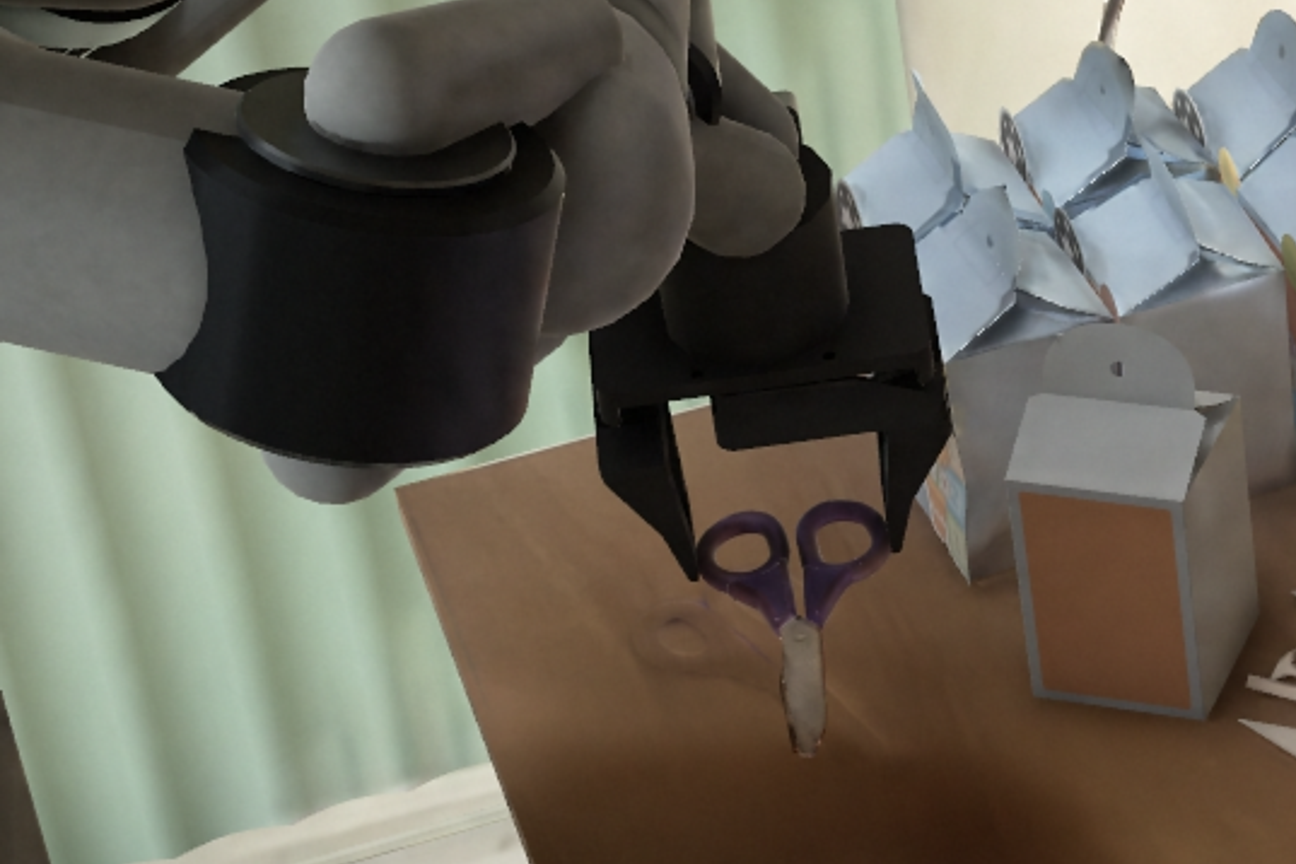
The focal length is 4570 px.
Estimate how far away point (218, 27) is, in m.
1.669
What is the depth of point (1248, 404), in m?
1.623
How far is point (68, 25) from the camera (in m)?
1.434
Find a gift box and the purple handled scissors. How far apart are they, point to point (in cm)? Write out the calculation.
Gift box: pixel (1171, 522), depth ≈ 149.6 cm
Purple handled scissors: pixel (800, 672), depth ≈ 140.0 cm
Difference across the image ≈ 13.0 cm
Depth difference = 149.6 - 140.0 = 9.6 cm
Straight-line distance = √(difference across the image² + depth difference²) = √(13.0² + 9.6²) = 16.2 cm
